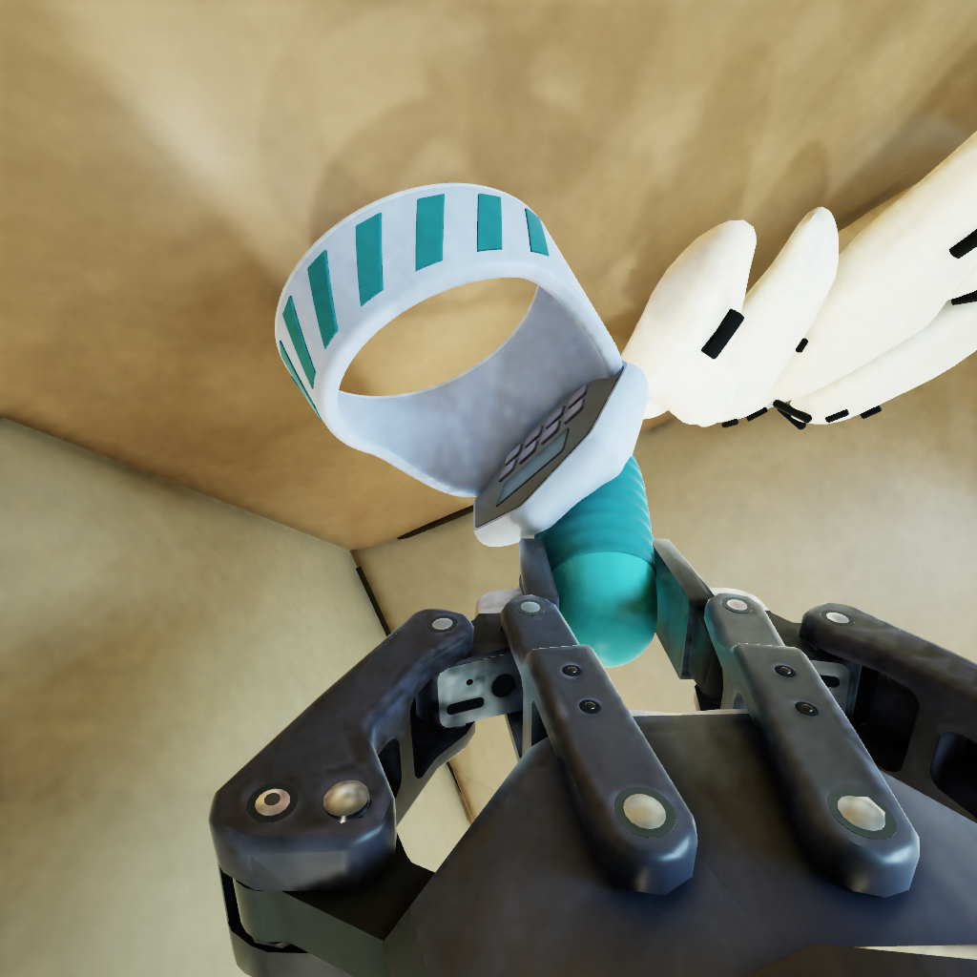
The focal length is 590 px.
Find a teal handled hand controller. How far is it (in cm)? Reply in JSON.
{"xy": [539, 399], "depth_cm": 20.2}
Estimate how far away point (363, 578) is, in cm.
48.1
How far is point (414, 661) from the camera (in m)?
0.106
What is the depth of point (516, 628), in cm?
11.6
